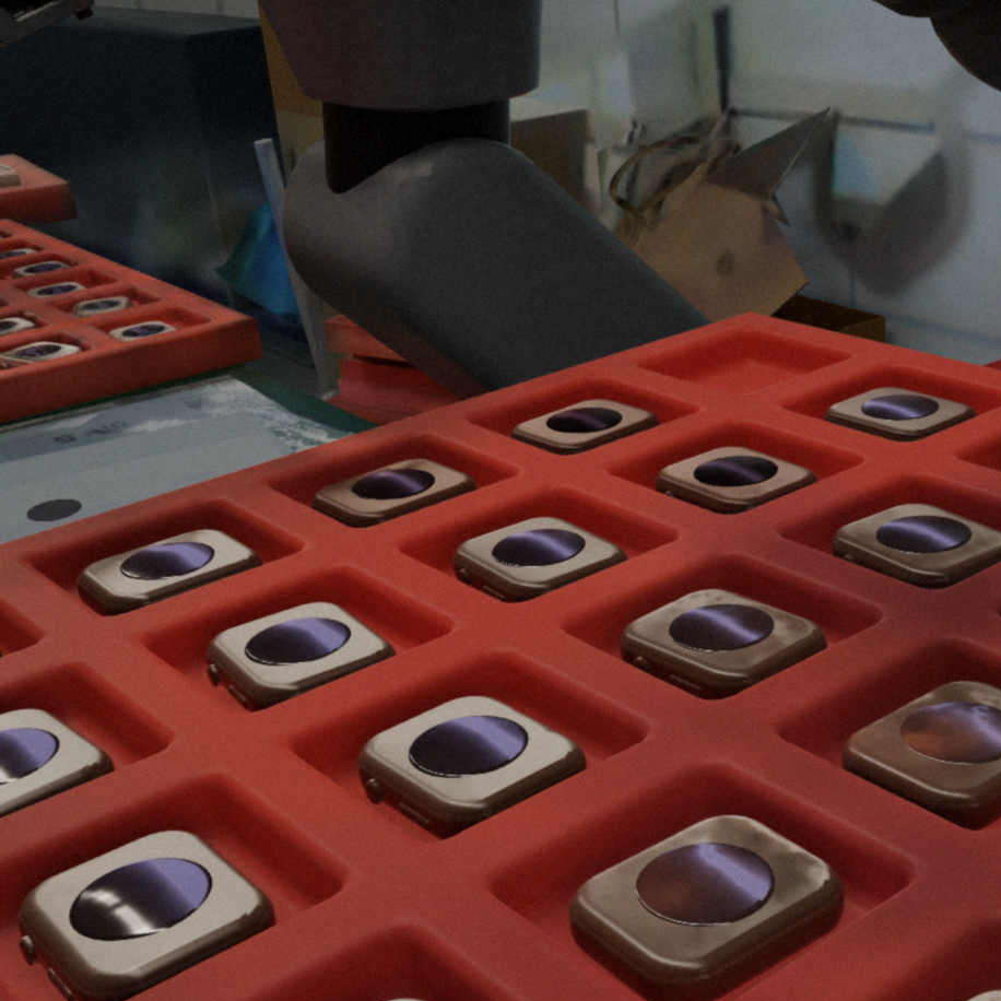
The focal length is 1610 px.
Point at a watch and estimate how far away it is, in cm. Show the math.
Location: (731, 925)
Edges: (602, 966), (816, 856)
Size in the image = sqrt((816 - 602)^2 + (966 - 856)^2) = 241 px
Real size: about 4.6 cm
Distance from the camera = focal length * real size / size in the image = 1610 * 4.6 / 241 = 30.7 cm
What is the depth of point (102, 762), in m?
0.356
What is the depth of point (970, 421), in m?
0.512
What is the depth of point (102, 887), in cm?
30.8
